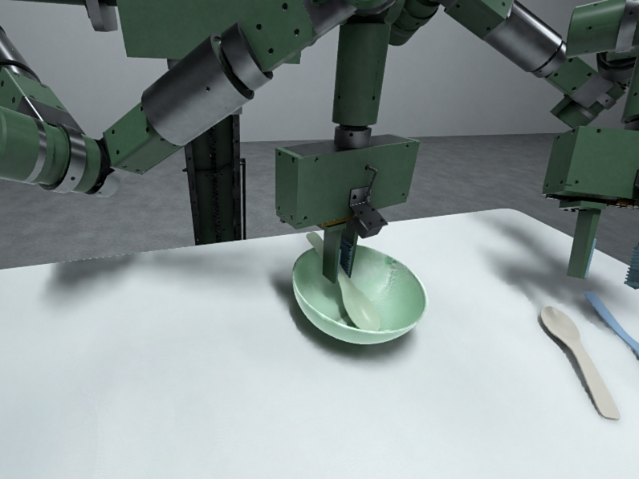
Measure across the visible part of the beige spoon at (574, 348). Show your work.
Actual span ≈ 15.1 cm
Endpoints: (548, 306), (618, 418)
Span in pixels = sqrt((618 - 548)^2 + (418 - 306)^2) = 132 px
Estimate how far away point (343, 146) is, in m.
0.322
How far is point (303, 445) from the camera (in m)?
0.291
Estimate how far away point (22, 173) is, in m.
0.300
